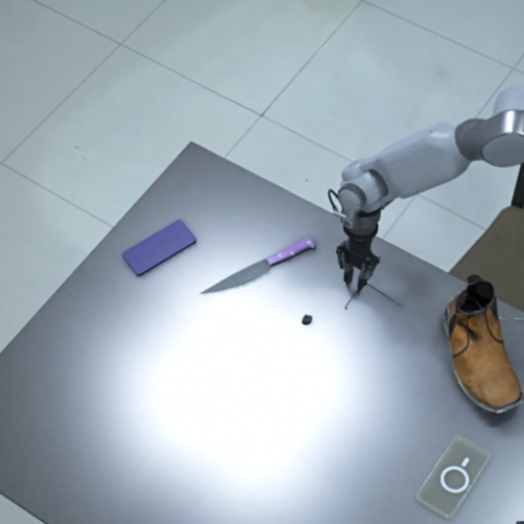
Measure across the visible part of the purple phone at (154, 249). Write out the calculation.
Actual size: about 15.4 cm
Endpoints: (129, 265), (188, 229)
Size in pixels = sqrt((188 - 129)^2 + (265 - 229)^2) = 69 px
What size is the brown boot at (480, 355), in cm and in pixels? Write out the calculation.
Actual size: about 25.5 cm
Endpoints: (463, 289), (496, 415)
Size in pixels = sqrt((496 - 463)^2 + (415 - 289)^2) = 130 px
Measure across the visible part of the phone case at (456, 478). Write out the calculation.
Actual size: about 8.6 cm
Endpoints: (436, 465), (471, 488)
Size in pixels = sqrt((471 - 436)^2 + (488 - 465)^2) = 42 px
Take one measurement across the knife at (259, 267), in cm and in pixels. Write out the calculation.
Actual size: about 25.3 cm
Endpoints: (210, 292), (314, 241)
Size in pixels = sqrt((314 - 210)^2 + (292 - 241)^2) = 116 px
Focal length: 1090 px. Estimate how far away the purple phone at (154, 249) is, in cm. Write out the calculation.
Depth = focal length * actual size / size in pixels = 1090 * 15.4 / 69 = 243.3 cm
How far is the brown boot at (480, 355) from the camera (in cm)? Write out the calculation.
Depth = focal length * actual size / size in pixels = 1090 * 25.5 / 130 = 213.8 cm
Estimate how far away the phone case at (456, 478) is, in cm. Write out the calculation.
Depth = focal length * actual size / size in pixels = 1090 * 8.6 / 42 = 223.2 cm
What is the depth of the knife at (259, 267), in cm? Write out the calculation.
Depth = focal length * actual size / size in pixels = 1090 * 25.3 / 116 = 237.7 cm
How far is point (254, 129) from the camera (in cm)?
355.3
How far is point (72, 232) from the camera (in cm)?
338.6
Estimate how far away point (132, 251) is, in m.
2.401
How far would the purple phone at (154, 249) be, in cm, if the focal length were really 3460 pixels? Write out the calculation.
Depth = focal length * actual size / size in pixels = 3460 * 15.4 / 69 = 772.2 cm
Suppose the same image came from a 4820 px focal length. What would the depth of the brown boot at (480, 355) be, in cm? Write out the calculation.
Depth = focal length * actual size / size in pixels = 4820 * 25.5 / 130 = 945.5 cm
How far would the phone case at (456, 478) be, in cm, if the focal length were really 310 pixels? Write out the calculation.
Depth = focal length * actual size / size in pixels = 310 * 8.6 / 42 = 63.5 cm
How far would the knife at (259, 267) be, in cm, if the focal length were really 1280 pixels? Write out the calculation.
Depth = focal length * actual size / size in pixels = 1280 * 25.3 / 116 = 279.2 cm
